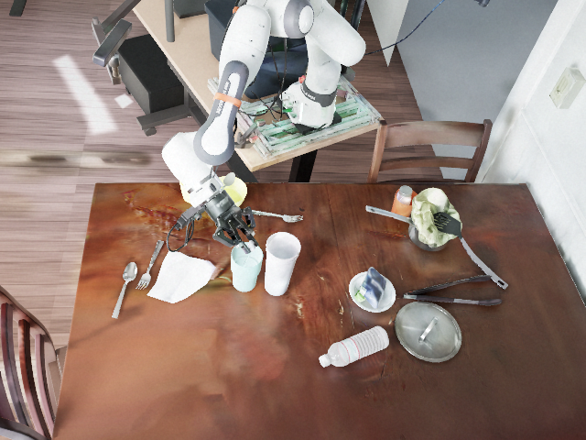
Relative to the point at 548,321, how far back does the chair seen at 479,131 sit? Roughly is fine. 0.3 meters.
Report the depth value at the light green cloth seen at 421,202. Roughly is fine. Looks like 1.8 meters.
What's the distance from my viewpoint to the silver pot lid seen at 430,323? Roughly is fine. Approximately 1.6 meters.
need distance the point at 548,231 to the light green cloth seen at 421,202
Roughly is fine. Around 0.5 meters.
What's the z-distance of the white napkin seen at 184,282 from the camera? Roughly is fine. The camera is 1.6 meters from the white napkin seen at 184,282.
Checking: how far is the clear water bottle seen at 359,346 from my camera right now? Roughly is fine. I'd estimate 1.5 meters.
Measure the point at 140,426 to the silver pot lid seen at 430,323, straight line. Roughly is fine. My estimate is 0.8 meters.
